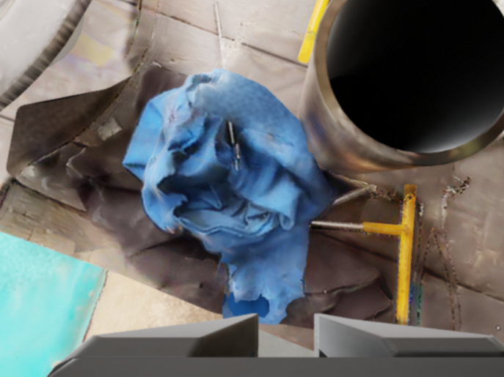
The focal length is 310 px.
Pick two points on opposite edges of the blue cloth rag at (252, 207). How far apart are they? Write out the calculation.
Physical span ≈ 18.7 cm
Endpoints: (164, 90), (305, 278)
Span in pixels = √((305 − 164)² + (278 − 90)²) = 235 px
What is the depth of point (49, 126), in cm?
27.1
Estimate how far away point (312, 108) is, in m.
0.163
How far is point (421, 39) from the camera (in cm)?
18.9
